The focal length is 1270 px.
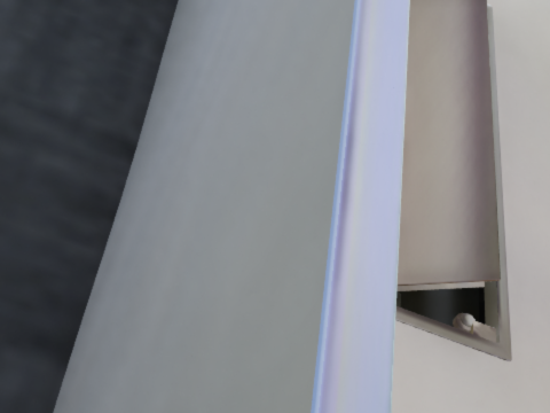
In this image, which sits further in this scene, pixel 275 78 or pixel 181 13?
pixel 181 13

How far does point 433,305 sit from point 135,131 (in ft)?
3.708

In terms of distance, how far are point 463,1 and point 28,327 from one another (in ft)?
2.768

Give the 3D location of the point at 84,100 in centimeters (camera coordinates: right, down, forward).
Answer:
(-32.3, -17.9, 216.1)

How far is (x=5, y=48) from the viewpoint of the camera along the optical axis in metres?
2.174

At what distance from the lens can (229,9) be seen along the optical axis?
1369 mm

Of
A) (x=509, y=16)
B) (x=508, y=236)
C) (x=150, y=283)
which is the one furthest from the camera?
(x=509, y=16)

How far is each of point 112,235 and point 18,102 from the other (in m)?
0.357

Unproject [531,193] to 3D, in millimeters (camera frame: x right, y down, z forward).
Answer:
(227, -12, 1125)

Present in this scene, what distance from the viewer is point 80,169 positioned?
2.040 metres

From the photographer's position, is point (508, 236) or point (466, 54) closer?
point (508, 236)

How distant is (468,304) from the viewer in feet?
3.710

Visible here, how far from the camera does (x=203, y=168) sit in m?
1.072

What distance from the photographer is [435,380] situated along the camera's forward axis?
91.4 cm

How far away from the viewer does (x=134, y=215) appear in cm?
159.6

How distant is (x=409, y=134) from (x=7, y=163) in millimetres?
1046

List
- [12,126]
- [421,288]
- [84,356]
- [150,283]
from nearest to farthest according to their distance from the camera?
[421,288], [150,283], [84,356], [12,126]

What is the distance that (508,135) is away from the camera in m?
1.176

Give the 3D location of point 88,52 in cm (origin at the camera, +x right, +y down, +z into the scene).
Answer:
(-32.9, -27.2, 225.6)

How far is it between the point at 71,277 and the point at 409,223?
0.969 m

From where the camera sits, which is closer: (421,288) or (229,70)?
(421,288)

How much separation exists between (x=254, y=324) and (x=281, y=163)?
0.130m

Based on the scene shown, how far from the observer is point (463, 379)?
0.926 metres
